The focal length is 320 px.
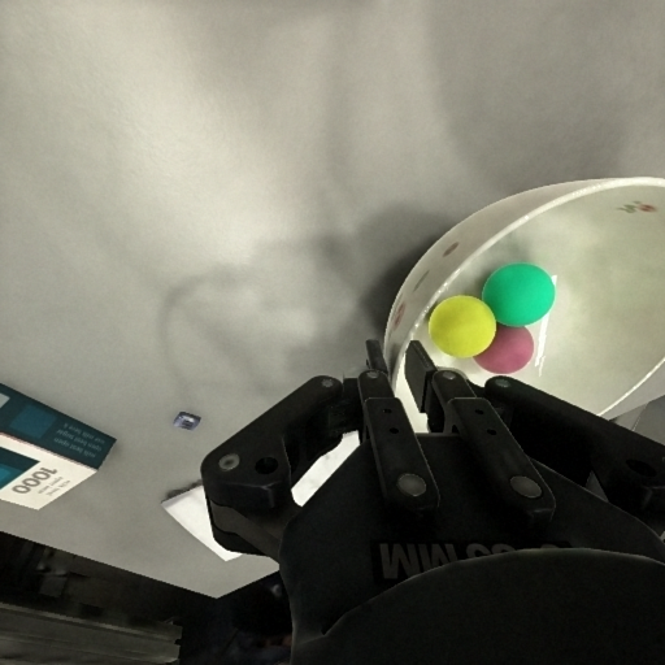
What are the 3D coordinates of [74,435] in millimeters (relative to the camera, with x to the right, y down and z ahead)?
(-177, 71, 217)

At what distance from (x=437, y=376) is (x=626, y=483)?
0.196 ft

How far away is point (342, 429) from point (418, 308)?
0.060 meters

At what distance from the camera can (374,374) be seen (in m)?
0.125

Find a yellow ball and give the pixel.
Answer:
[448, 330]

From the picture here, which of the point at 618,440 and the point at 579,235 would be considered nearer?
the point at 618,440

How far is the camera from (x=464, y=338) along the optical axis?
18.5 centimetres

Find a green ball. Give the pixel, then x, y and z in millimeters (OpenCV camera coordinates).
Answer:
[529, 292], at (112, -22, 180)

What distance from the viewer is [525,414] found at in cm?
11.9

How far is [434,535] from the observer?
0.067m

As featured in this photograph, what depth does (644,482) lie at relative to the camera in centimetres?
7.7

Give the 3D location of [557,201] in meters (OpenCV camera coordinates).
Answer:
(0.083, -0.048, 0.118)

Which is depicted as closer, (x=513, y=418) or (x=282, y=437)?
(x=282, y=437)

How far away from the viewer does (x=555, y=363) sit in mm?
237

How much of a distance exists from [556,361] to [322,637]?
25.6cm

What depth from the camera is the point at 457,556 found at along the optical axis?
63mm

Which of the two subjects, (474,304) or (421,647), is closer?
(421,647)

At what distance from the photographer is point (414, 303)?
0.142m

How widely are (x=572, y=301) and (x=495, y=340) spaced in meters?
0.070
